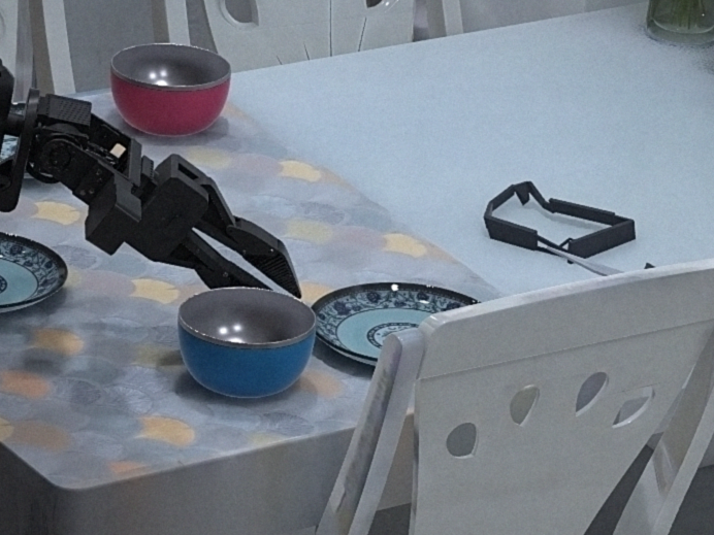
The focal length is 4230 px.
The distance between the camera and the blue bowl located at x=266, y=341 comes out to 3.8 metres.
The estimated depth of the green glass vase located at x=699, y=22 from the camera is 4.6 metres.
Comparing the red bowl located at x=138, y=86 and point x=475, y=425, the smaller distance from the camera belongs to point x=475, y=425.
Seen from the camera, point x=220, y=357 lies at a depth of 3.7 metres.
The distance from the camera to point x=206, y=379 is 3.7 metres.
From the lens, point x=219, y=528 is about 3.6 metres away.
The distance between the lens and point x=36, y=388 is 3.7 metres.
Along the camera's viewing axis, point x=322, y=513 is 3.7 metres out.
